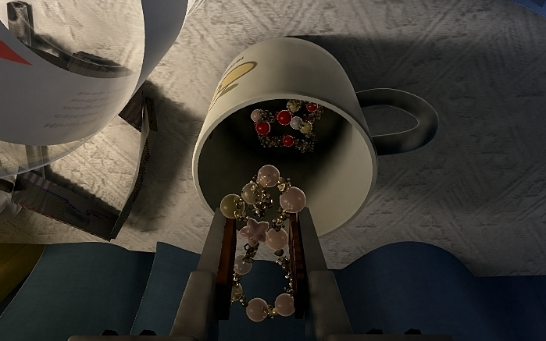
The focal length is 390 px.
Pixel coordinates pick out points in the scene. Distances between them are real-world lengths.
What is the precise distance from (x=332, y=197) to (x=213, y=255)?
11.4 centimetres

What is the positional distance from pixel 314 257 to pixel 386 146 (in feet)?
0.284

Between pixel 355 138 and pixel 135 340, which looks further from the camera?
pixel 355 138

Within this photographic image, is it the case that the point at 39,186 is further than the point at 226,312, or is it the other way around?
the point at 39,186

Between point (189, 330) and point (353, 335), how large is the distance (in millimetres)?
36

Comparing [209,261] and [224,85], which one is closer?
[209,261]

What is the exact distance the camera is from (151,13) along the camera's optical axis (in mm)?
84

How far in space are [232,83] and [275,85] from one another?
0.031 metres

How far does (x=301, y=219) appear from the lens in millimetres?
135

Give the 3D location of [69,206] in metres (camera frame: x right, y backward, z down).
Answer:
(-0.152, -0.284, 0.027)

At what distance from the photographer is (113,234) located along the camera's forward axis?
285mm

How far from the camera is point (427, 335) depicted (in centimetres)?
7.9

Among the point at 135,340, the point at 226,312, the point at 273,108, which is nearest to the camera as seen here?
the point at 135,340

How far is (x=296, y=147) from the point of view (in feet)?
0.834

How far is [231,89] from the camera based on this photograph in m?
0.181

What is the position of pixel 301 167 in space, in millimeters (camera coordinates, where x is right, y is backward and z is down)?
(19, -259, -2)

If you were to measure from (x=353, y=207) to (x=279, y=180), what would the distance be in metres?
0.079

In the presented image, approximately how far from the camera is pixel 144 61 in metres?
0.085

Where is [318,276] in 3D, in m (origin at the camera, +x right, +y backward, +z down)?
(0.012, -0.103, 0.028)

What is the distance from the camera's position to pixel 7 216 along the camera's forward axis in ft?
0.995

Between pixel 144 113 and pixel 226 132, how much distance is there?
0.054 metres

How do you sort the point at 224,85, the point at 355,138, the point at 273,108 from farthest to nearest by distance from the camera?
the point at 273,108
the point at 355,138
the point at 224,85

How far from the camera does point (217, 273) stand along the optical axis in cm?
11.1
